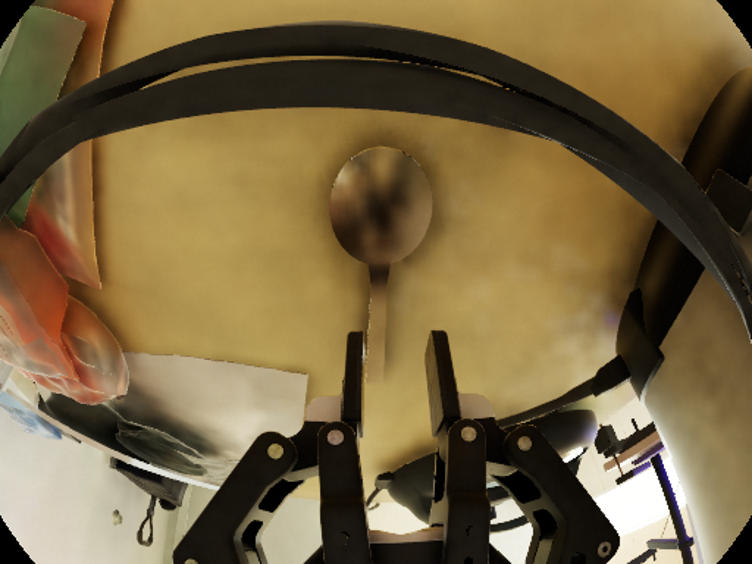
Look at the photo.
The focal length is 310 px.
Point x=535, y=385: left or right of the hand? Should be right.
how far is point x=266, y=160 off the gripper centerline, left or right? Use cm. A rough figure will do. Just about 4 centimetres left.
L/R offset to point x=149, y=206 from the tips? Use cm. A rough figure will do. Roughly 10 centimetres left.
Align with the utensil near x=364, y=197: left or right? Left, that's it.
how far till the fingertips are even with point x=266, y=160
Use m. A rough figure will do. I'd say 0.02 metres.
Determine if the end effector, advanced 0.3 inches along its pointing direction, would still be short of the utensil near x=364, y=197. yes
